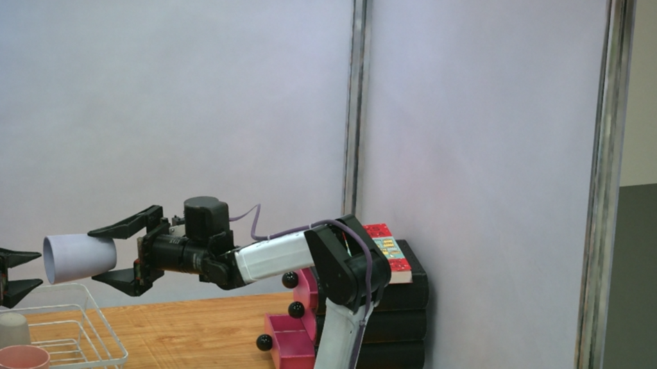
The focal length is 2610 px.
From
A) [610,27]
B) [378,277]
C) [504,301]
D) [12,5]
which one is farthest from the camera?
[12,5]

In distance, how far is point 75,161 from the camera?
4620 millimetres

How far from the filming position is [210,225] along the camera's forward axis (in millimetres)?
4102

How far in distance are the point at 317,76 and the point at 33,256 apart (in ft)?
2.607

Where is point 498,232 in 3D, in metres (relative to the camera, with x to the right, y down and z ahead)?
(0.273, 0.077, 4.188)

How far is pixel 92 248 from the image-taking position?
13.650 feet

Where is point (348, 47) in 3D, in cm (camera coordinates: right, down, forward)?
(3.7, -24.8, 471.3)

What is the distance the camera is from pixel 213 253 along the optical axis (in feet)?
13.471

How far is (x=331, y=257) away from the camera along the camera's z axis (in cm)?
389.9

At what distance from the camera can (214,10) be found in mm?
4600

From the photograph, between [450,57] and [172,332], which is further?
[172,332]

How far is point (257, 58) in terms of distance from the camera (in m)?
4.662

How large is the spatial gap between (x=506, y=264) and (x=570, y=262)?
0.252m

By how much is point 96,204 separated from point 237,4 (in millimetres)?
439

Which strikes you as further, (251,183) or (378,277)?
(251,183)

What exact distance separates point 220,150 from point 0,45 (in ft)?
1.514

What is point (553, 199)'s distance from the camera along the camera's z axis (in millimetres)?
3966
